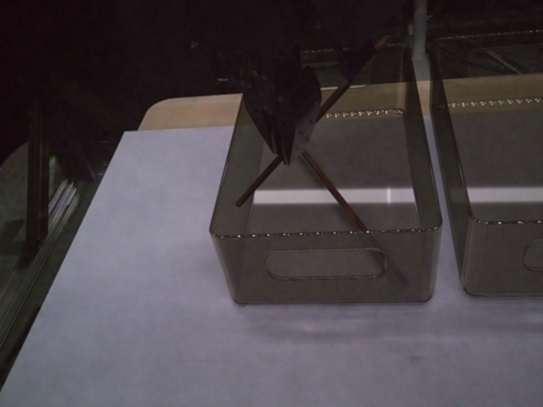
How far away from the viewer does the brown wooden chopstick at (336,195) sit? 49.6 centimeters
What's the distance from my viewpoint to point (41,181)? 143.9 centimeters
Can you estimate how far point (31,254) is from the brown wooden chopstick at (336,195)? 115.3 centimeters
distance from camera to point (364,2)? 28.3 centimeters
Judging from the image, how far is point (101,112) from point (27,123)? 56.4 centimeters
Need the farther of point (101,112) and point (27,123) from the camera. point (27,123)
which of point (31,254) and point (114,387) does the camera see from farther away point (31,254)
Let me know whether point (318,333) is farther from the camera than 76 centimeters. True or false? false
